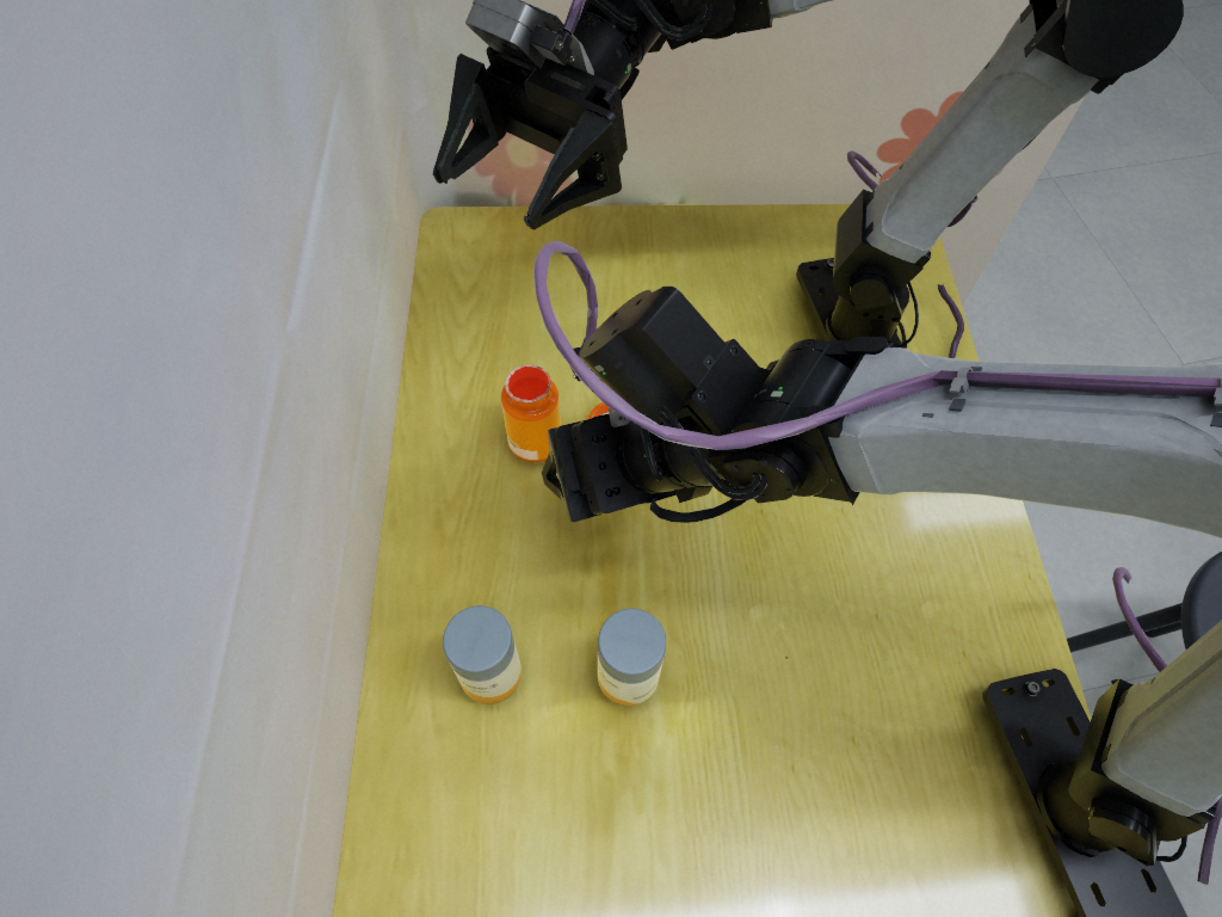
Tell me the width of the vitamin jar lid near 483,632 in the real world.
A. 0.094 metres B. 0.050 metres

B

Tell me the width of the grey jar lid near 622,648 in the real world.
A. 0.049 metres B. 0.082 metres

A

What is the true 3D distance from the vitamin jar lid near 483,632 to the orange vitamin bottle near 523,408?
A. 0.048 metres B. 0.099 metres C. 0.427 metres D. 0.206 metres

D

